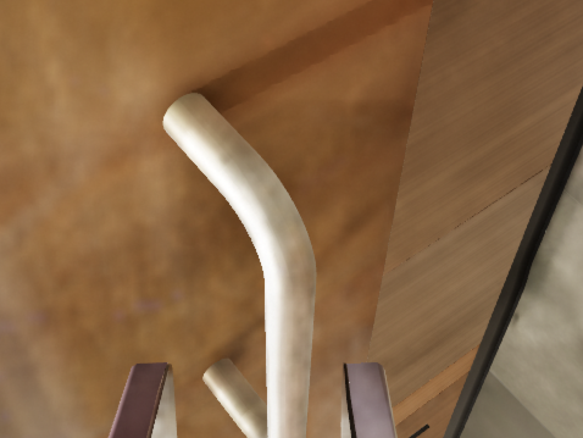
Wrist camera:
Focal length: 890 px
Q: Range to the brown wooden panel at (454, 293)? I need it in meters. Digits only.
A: 1.320
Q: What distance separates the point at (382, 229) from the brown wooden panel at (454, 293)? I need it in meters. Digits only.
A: 1.110
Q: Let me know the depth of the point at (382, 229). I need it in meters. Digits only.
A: 0.237
